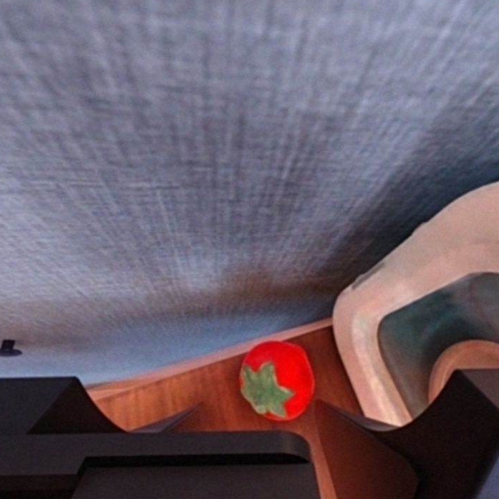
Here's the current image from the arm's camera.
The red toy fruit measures 1.5 in across.
